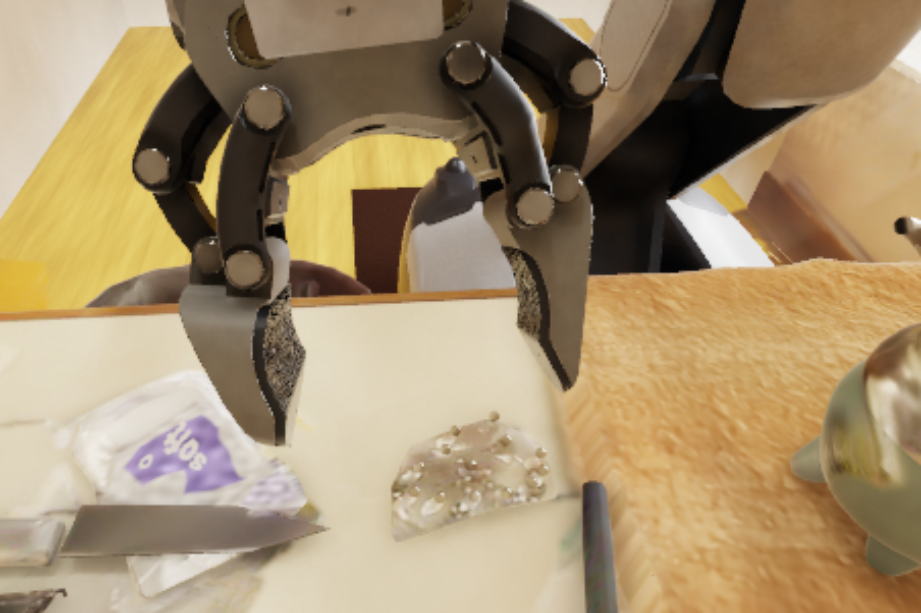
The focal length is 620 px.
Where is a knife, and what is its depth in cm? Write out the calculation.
Position in the image: (127, 524)
Edge pixels: (39, 517), (41, 568)
Span in pixels = √((41 - 39)² + (568 - 517)²) = 51 px
True span ≈ 2.0 cm
Depth = focal length × true span / span in pixels = 620 × 2.0 / 51 = 24.3 cm
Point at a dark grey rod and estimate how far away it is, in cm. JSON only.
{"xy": [598, 605], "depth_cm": 22.3}
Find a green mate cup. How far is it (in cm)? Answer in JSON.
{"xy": [901, 471], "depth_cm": 20.3}
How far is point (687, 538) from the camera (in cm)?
24.1
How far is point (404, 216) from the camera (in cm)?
169.8
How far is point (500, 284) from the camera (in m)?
0.932
